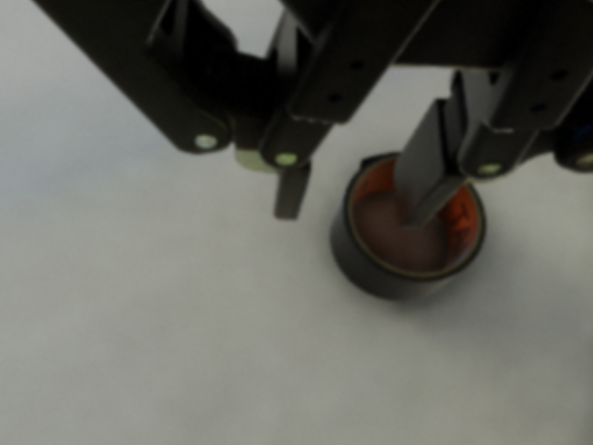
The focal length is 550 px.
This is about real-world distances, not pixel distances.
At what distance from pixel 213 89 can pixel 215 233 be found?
4.05 inches

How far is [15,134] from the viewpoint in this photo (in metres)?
0.217

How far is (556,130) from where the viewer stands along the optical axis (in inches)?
5.01

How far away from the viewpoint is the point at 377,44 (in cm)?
8.6

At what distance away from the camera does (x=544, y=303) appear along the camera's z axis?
21.8cm

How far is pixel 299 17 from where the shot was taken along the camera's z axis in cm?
9.2

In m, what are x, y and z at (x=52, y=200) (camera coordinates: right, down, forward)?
(-0.097, -0.009, 0.209)

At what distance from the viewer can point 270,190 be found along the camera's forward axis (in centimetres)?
22.2

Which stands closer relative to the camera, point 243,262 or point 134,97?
point 134,97

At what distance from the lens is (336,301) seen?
0.208 metres

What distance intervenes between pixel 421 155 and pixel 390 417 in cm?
9.4

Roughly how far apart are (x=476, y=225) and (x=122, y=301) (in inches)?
5.00

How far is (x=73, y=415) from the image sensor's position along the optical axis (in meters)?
0.181

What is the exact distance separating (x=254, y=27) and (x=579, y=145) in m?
0.166

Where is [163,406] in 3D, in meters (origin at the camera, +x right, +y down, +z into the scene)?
(-0.047, 0.064, 0.186)
